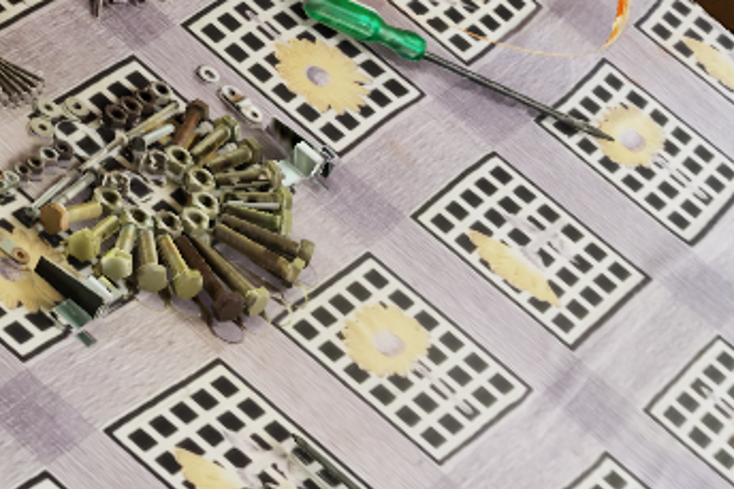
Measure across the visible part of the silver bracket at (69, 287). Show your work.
Actual span ≈ 4.6 cm
Edges: (40, 258), (97, 315)
Span in pixels = √((97 - 40)² + (315 - 258)²) = 81 px
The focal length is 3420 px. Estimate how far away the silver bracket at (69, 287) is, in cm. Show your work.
Depth = focal length · actual span / span in pixels = 3420 · 4.6 / 81 = 194.2 cm
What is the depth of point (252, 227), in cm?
203.1
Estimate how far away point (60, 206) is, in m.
1.95
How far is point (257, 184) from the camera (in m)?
2.07
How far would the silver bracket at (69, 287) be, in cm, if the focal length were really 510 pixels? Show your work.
Depth = focal length · actual span / span in pixels = 510 · 4.6 / 81 = 29.0 cm
